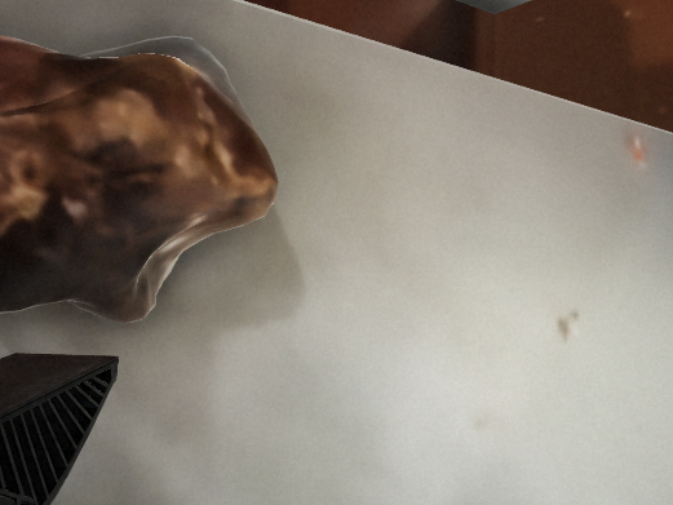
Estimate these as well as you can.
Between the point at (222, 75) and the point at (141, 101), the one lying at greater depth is the point at (222, 75).
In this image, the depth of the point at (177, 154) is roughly 208 mm.
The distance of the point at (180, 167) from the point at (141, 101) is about 20 mm.
